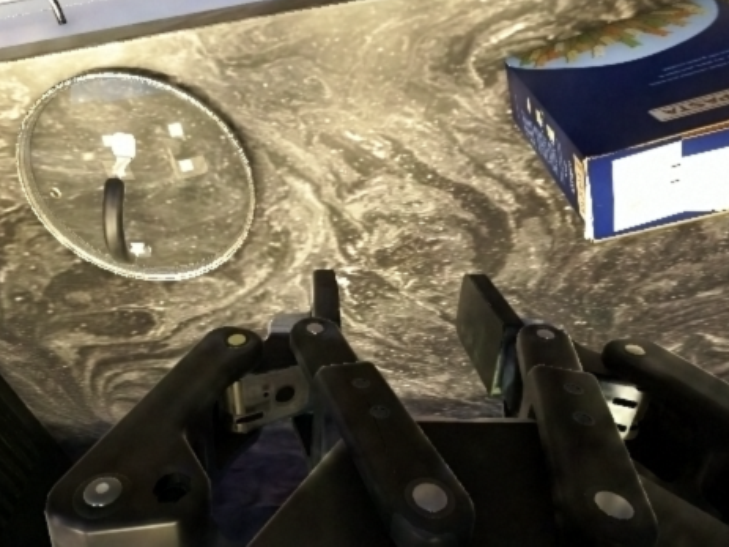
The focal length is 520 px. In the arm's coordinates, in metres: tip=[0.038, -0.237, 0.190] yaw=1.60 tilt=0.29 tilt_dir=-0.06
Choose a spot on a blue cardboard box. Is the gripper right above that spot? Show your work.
Blue cardboard box: at (657, 101)
Going straight down, the gripper lands at: (363, 80)
Offset right in the picture ≈ 0.124 m
Offset up in the picture ≈ 0.029 m, ignoring height (the point only appears below the landing spot because of the viewpoint)
Picture right, in the arm's axes = (cos(yaw), sin(yaw)) = (cos(1.60), sin(1.60)) = (-0.029, 1.000)
Picture up, in the arm's axes = (-sin(yaw), cos(yaw)) = (-1.000, -0.029)
Move = offset right × picture right + offset up × picture up = 0.124 × (-0.029, 1.000) + 0.029 × (-1.000, -0.029) = (-0.033, 0.123) m
Goal = tip + move = (0.038, -0.237) + (-0.033, 0.123) = (0.005, -0.114) m
Distance to move = √((-0.033)² + 0.123²) = 0.127 m
Lined up (within 0.02 m)? 0.127 ≥ 0.02, so no
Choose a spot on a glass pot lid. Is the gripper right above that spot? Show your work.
Glass pot lid: at (136, 186)
Going straight down, the gripper lands at: (363, 80)
Offset right in the picture ≈ -0.147 m
Offset up in the picture ≈ -0.067 m
Picture right, in the arm's axes = (cos(yaw), sin(yaw)) = (cos(1.60), sin(1.60)) = (-0.029, 1.000)
Picture up, in the arm's axes = (-sin(yaw), cos(yaw)) = (-1.000, -0.029)
Move = offset right × picture right + offset up × picture up = -0.147 × (-0.029, 1.000) + (-0.067) × (-1.000, -0.029) = (0.071, -0.145) m
Goal = tip + move = (0.038, -0.237) + (0.071, -0.145) = (0.109, -0.382) m
Distance to move = √(0.071² + (-0.145)²) = 0.161 m
Lined up (within 0.02 m)? 0.161 ≥ 0.02, so no
